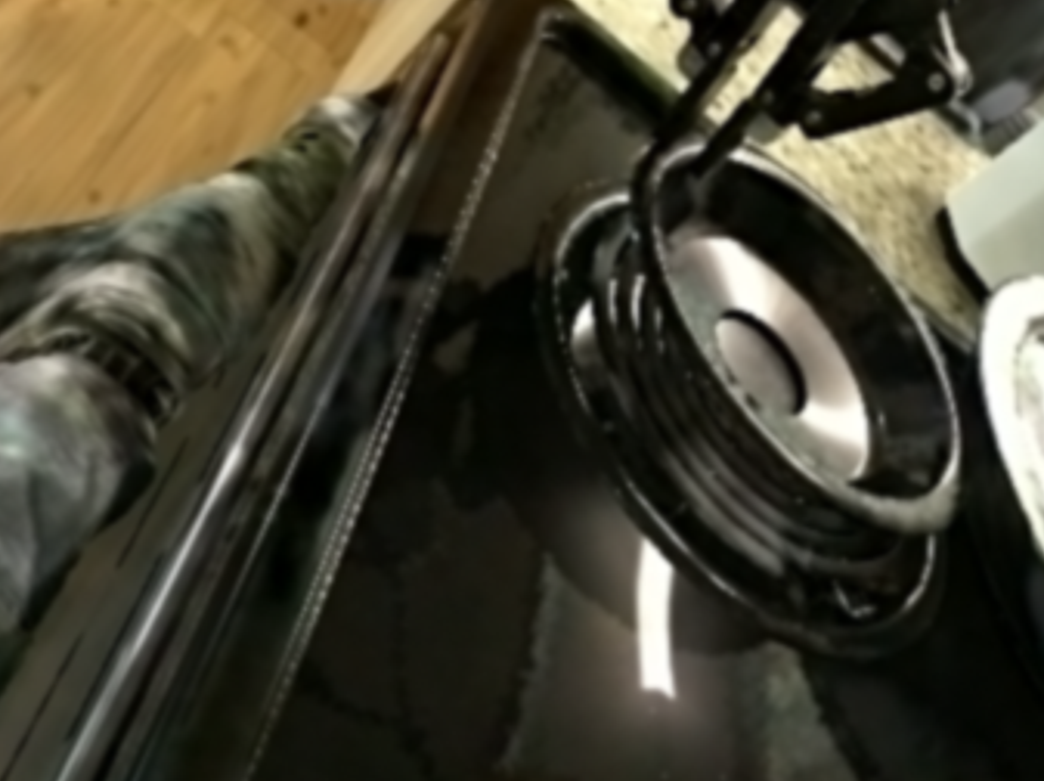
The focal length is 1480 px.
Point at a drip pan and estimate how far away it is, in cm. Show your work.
Location: (751, 289)
Edges: (648, 146), (950, 523)
Span in pixels = √((950 − 648)² + (523 − 146)²) = 483 px
Actual span ≈ 18.3 cm
Depth = focal length × actual span ÷ span in pixels = 1480 × 18.3 ÷ 483 = 56.1 cm
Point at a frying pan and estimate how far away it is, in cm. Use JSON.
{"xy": [1030, 590], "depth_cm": 59.0}
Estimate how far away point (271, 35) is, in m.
2.09
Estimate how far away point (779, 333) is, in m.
0.61
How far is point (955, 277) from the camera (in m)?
0.98
